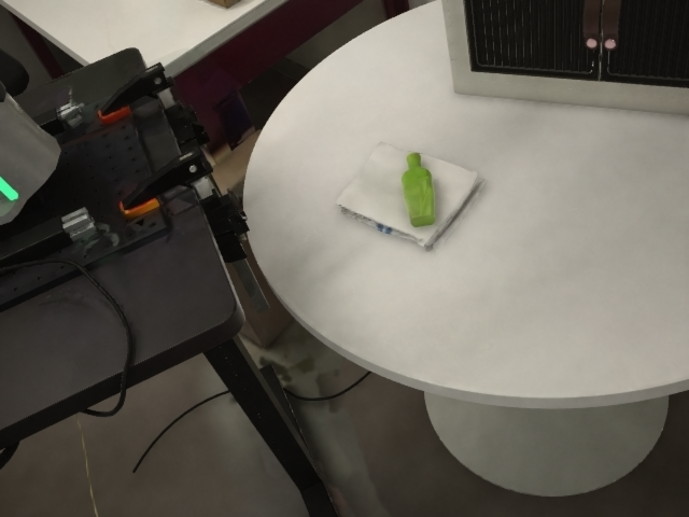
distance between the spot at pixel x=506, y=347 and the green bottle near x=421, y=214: 0.22 m.
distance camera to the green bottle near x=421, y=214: 0.89 m.
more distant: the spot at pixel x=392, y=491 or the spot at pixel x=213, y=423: The spot at pixel x=213, y=423.
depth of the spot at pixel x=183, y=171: 0.71 m.
